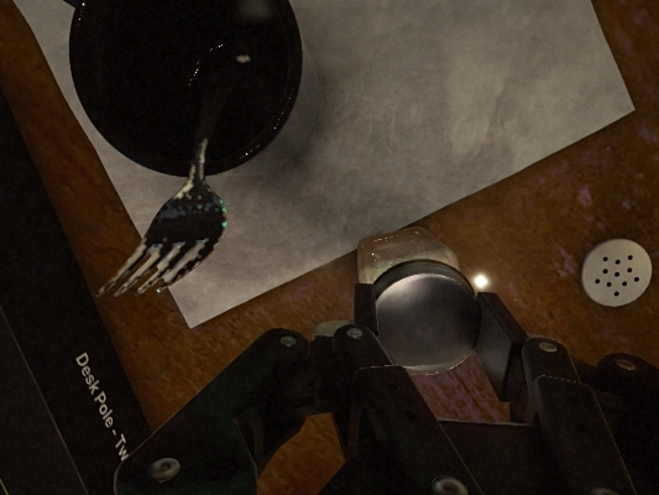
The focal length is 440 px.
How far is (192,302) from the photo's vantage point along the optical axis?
0.26 m

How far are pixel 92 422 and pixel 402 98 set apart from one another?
0.24 m

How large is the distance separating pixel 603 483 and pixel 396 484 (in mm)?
35

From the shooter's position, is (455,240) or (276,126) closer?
(276,126)

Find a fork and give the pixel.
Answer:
[189, 225]

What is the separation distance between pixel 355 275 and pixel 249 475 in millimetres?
193

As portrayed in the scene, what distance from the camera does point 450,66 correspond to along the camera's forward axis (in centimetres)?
24.3

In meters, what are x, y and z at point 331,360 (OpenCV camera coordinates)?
(0.001, 0.031, 0.121)

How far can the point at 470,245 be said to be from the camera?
0.851 ft

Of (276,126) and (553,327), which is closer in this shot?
(276,126)

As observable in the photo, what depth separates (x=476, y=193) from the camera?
25.5cm

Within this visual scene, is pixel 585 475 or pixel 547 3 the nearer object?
pixel 585 475

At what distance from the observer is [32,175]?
261 millimetres

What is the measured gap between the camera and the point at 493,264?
26.0 cm

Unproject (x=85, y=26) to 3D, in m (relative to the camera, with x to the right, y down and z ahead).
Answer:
(-0.086, -0.078, 0.159)

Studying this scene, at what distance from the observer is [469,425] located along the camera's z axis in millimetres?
96

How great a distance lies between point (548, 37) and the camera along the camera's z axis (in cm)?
23.8

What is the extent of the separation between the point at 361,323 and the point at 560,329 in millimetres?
184
